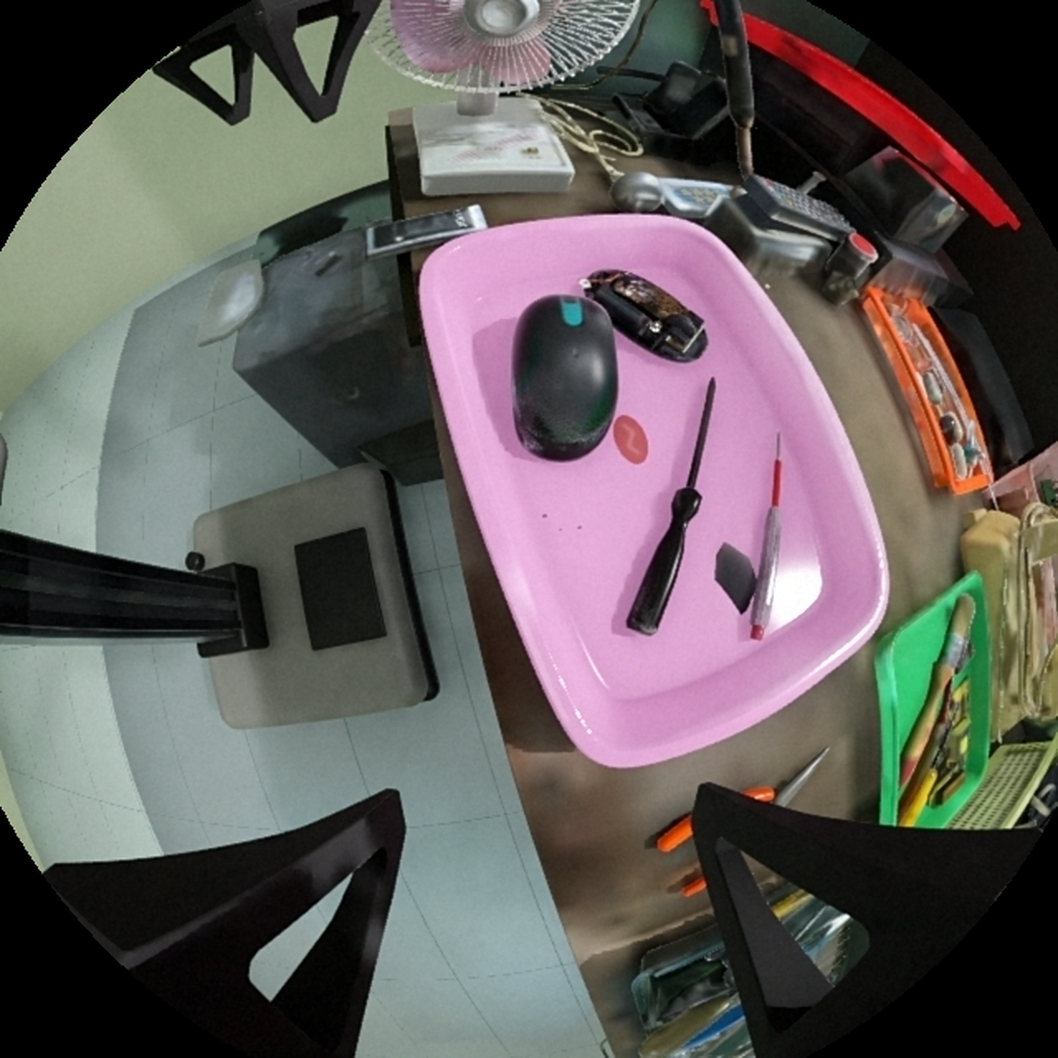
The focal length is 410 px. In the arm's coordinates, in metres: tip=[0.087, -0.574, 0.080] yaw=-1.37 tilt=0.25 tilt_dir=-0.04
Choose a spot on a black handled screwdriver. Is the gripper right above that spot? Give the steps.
Black handled screwdriver: pixel (657, 594)
Where the gripper would land: (524, 706)
Offset right in the image ≈ 0.063 m
Offset up in the image ≈ 0.055 m
Image right, in the arm's axes = (cos(yaw), sin(yaw)) = (cos(-1.37), sin(-1.37)) = (0.199, -0.980)
Image up, in the arm's axes = (-sin(yaw), cos(yaw)) = (0.980, 0.199)
Move = offset right * image right + offset up * image up = 0.063 * (0.199, -0.980) + 0.055 * (0.980, 0.199) = (0.066, -0.051) m
Target = tip + move = (0.087, -0.574) + (0.066, -0.051) = (0.153, -0.625) m
Length of the move = sqrt(0.066^2 + (-0.051)^2) = 0.083 m
Lined up (within 0.02 m)? 0.083 >= 0.02, so no
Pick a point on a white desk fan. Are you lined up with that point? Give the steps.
White desk fan: pixel (480, 161)
Where the gripper would land: (524, 706)
Offset right in the image ≈ -0.038 m
Offset up in the image ≈ 0.393 m
Image right, in the arm's axes = (cos(yaw), sin(yaw)) = (cos(-1.37), sin(-1.37)) = (0.199, -0.980)
Image up, in the arm's axes = (-sin(yaw), cos(yaw)) = (0.980, 0.199)
Move = offset right * image right + offset up * image up = -0.038 * (0.199, -0.980) + 0.393 * (0.980, 0.199) = (0.378, 0.115) m
Target = tip + move = (0.087, -0.574) + (0.378, 0.115) = (0.465, -0.459) m
Length of the move = sqrt(0.378^2 + 0.115^2) = 0.395 m
Lined up (within 0.02 m)? 0.395 >= 0.02, so no
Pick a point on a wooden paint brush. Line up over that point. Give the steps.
Wooden paint brush: pixel (910, 749)
Where the gripper would land: (524, 706)
Offset right in the image ≈ 0.287 m
Offset up in the image ≈ -0.078 m
Image right, in the arm's axes = (cos(yaw), sin(yaw)) = (cos(-1.37), sin(-1.37)) = (0.199, -0.980)
Image up, in the arm's axes = (-sin(yaw), cos(yaw)) = (0.980, 0.199)
Move = offset right * image right + offset up * image up = 0.287 * (0.199, -0.980) + (-0.078) * (0.980, 0.199) = (-0.019, -0.297) m
Target = tip + move = (0.087, -0.574) + (-0.019, -0.297) = (0.068, -0.871) m
Length of the move = sqrt((-0.019)^2 + (-0.297)^2) = 0.298 m
Lined up already (within 0.02 m)? 0.298 >= 0.02, so no
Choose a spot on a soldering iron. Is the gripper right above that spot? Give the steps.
Soldering iron: pixel (741, 121)
Where the gripper would land: (524, 706)
Offset right in the image ≈ 0.163 m
Offset up in the image ≈ 0.396 m
Image right, in the arm's axes = (cos(yaw), sin(yaw)) = (cos(-1.37), sin(-1.37)) = (0.199, -0.980)
Image up, in the arm's axes = (-sin(yaw), cos(yaw)) = (0.980, 0.199)
Move = offset right * image right + offset up * image up = 0.163 * (0.199, -0.980) + 0.396 * (0.980, 0.199) = (0.421, -0.081) m
Target = tip + move = (0.087, -0.574) + (0.421, -0.081) = (0.508, -0.655) m
Length of the move = sqrt(0.421^2 + (-0.081)^2) = 0.429 m
Lined up (within 0.02 m)? 0.429 >= 0.02, so no
